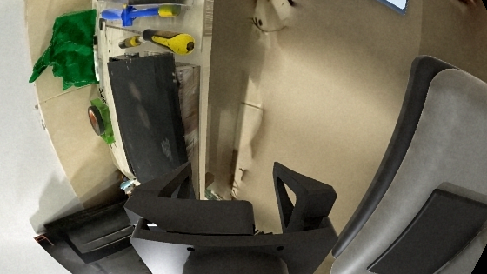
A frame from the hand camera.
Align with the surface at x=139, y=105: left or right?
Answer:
left
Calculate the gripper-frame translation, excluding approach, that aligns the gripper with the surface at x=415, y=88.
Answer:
right by 10.4 in, then up by 3.2 in
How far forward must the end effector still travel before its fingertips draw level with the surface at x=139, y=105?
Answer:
approx. 7.1 in
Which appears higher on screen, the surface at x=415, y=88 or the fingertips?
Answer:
the surface at x=415, y=88
